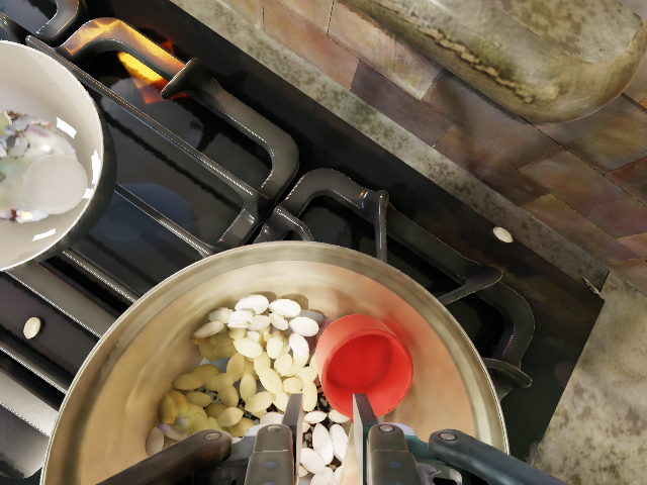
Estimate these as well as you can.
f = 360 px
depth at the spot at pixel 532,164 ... 28.2 centimeters.
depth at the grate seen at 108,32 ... 28.7 centimeters.
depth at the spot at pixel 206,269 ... 15.3 centimeters.
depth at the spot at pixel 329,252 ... 15.9 centimeters.
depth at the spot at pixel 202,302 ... 19.1 centimeters.
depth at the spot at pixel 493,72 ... 16.8 centimeters.
